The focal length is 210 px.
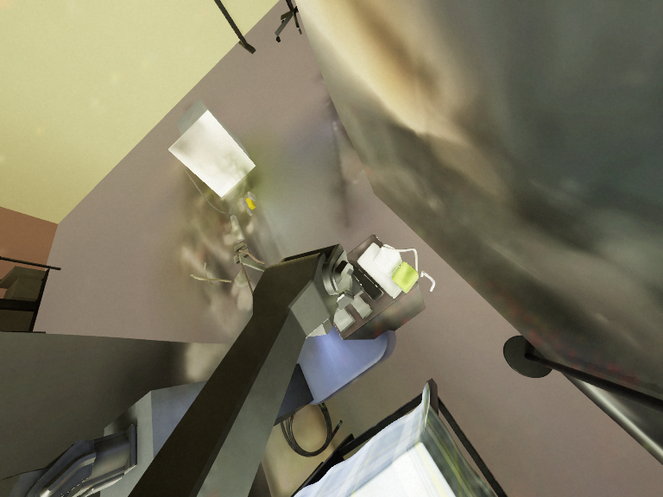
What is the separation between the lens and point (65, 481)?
0.299 metres

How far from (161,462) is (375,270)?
0.478 metres

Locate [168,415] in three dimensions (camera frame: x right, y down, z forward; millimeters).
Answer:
(-319, 327, 420)

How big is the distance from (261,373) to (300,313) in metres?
0.058

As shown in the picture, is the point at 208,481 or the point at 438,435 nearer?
the point at 208,481

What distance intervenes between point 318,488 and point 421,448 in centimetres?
22.4

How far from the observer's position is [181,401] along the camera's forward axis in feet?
1.487

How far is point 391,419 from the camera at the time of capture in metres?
0.721

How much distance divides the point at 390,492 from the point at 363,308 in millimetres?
315

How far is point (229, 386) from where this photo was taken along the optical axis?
0.413ft

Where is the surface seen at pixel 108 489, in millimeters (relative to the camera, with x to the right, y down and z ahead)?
(-396, 428, 380)

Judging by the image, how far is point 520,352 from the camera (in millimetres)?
785

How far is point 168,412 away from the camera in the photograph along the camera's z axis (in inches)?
16.68

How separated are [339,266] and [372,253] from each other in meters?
0.339

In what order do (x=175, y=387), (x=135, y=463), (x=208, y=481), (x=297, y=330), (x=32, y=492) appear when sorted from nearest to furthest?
(x=208, y=481) < (x=297, y=330) < (x=32, y=492) < (x=135, y=463) < (x=175, y=387)

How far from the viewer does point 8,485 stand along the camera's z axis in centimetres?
27.2

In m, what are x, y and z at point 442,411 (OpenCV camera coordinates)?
(0.350, 0.513, 0.676)

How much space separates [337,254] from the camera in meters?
0.246

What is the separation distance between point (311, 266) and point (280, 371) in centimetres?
9.1

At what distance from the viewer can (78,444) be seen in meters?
0.330

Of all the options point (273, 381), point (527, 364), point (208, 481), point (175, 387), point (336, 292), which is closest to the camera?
point (208, 481)

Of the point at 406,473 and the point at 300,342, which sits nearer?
the point at 300,342

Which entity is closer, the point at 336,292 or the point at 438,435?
the point at 336,292
